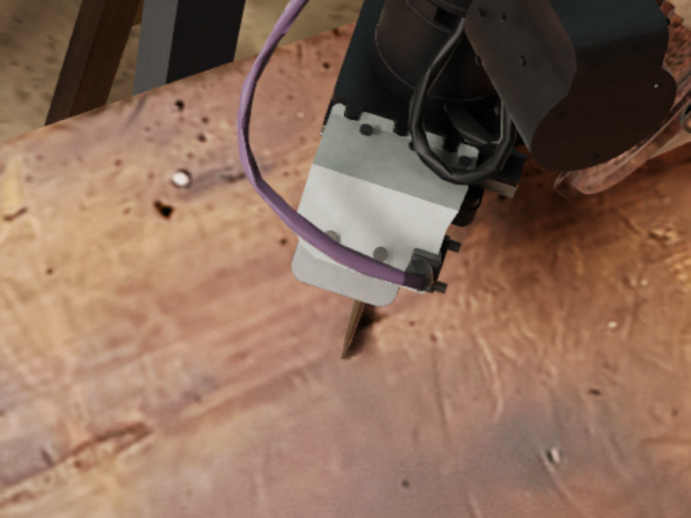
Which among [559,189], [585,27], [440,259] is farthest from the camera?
[559,189]

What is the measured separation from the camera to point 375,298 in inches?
34.18

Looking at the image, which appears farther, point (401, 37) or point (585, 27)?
point (401, 37)

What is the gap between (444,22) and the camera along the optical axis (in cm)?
86.2

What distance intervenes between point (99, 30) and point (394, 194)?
2.216 ft

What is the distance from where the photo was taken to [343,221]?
2.819 feet

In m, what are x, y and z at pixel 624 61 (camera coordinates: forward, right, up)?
(0.779, 0.095, 0.067)

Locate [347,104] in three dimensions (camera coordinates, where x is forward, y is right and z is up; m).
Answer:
(0.895, 0.001, 0.060)

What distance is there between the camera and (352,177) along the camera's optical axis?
85.6 cm

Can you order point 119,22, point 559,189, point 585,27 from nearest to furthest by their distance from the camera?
1. point 585,27
2. point 559,189
3. point 119,22

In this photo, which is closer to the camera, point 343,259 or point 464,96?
point 343,259

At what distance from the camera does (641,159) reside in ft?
3.017

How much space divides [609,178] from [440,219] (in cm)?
11.1

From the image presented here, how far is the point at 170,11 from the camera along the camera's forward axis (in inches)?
50.12

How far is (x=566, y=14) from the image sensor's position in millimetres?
774

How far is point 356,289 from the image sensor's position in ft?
2.847

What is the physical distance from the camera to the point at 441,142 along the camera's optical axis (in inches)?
35.24

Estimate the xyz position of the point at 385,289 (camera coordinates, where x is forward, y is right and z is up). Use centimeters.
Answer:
(86.7, 1.5, -1.1)

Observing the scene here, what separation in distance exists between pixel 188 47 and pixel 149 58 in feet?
0.185

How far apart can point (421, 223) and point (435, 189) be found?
0.016 m

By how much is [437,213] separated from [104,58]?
0.707m
